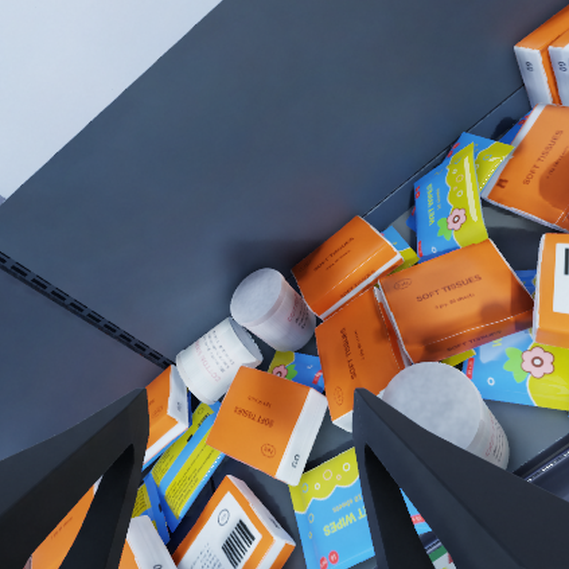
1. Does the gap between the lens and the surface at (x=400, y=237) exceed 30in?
No
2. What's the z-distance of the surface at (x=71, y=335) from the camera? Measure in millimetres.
Roughly 524mm
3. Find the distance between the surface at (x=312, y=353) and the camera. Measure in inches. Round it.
Roughly 21in
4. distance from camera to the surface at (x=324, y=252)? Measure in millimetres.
Roughly 545mm
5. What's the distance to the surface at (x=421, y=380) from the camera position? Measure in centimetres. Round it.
Roughly 36cm
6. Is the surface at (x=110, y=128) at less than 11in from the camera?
No
